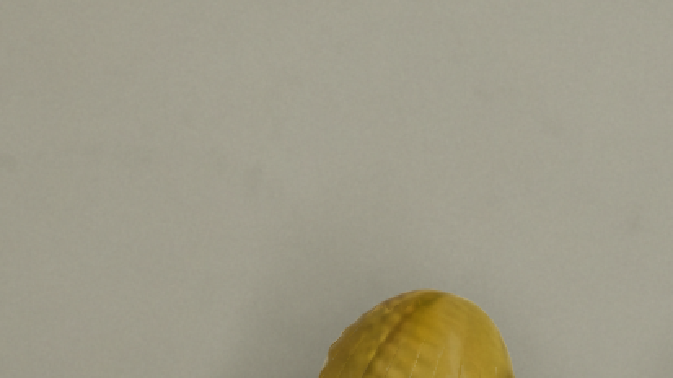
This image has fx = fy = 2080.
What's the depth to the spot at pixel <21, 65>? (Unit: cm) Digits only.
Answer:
41.9
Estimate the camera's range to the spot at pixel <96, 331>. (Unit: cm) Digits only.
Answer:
40.0
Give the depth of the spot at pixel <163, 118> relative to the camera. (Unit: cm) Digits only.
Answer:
41.6
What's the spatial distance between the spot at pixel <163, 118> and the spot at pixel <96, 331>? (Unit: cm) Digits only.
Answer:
4.6
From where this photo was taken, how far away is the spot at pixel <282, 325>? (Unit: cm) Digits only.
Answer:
40.1
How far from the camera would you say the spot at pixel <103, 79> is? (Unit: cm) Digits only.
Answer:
41.9
